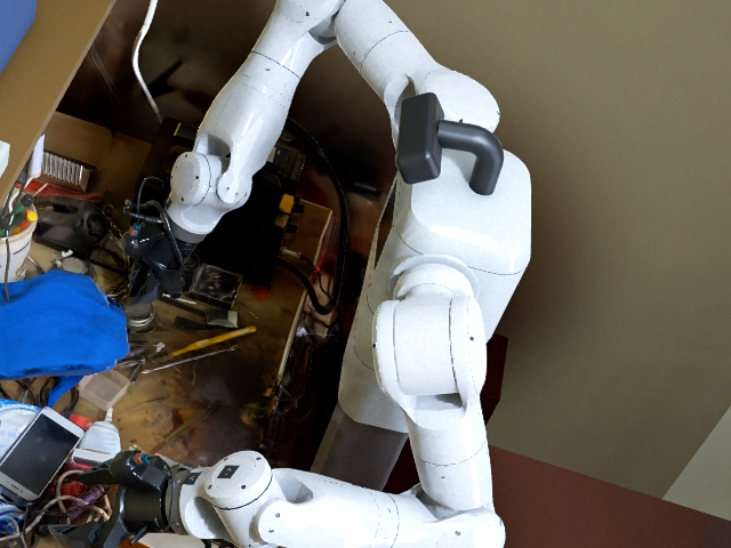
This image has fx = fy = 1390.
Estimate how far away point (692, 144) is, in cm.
253.1
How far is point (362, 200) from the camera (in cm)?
276.9
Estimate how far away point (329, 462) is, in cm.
204.9
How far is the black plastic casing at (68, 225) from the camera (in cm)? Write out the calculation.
Real span ≈ 8.2 cm
Opposite edges: (61, 245), (78, 198)
Apparent span = √((78 - 61)² + (245 - 198)²) = 50 px
Depth = focal length · real span / apparent span = 1390 · 8.2 / 50 = 228.0 cm
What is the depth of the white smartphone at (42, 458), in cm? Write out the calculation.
Real span ≈ 7.4 cm
Opposite edges: (16, 439), (58, 470)
Apparent span = √((58 - 16)² + (470 - 439)²) = 52 px
Depth = focal length · real span / apparent span = 1390 · 7.4 / 52 = 197.8 cm
